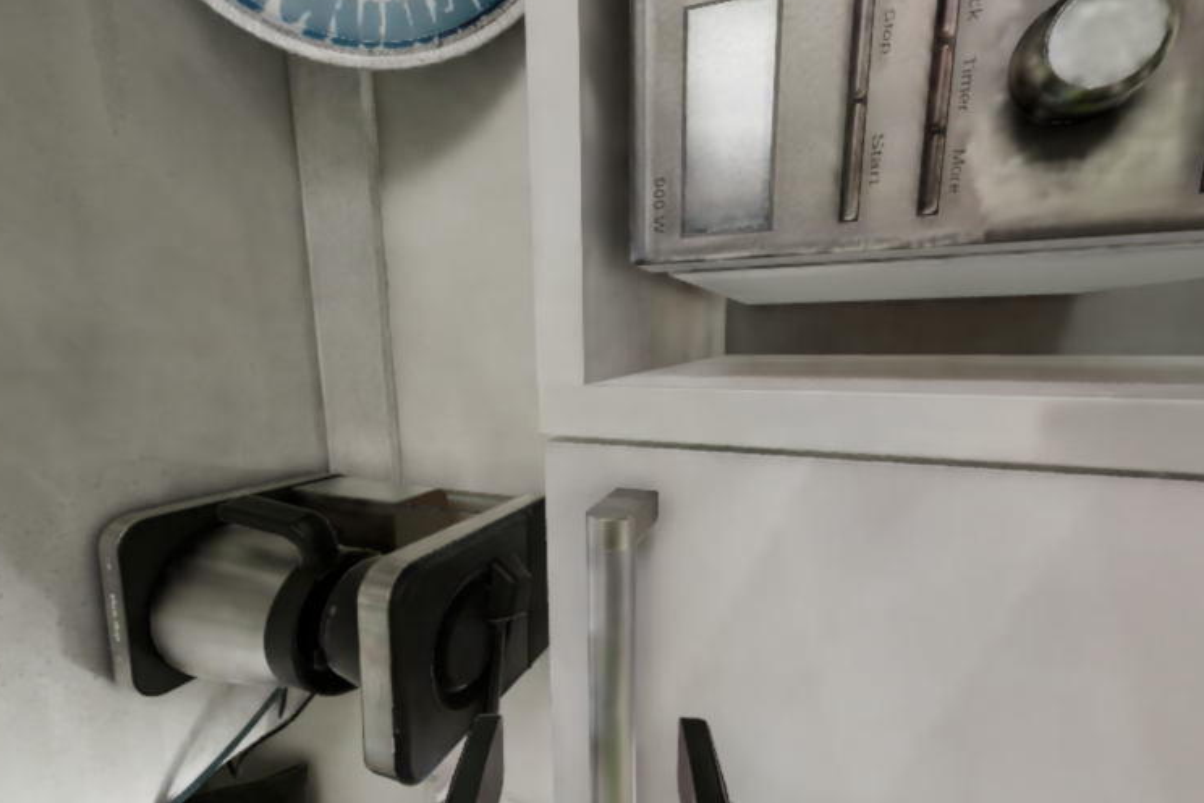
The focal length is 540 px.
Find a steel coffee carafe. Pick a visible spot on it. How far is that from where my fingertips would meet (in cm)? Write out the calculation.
Where the fingertips would meet: pixel (589, 740), depth ~ 14.8 cm
Steel coffee carafe: pixel (264, 593), depth ~ 46.6 cm
Ahead = object depth - fingertip depth = 46.6 - 14.8 = 31.8 cm
Right of the fingertips ~ -28.7 cm
Down from the fingertips ~ 5.0 cm
Straight-line distance = sqrt(ahead**2 + right**2 + down**2) = sqrt(31.8**2 + (-28.7)**2 + 5.0**2) = 43.1 cm
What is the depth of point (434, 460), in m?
0.684
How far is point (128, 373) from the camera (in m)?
0.501
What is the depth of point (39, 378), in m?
0.442
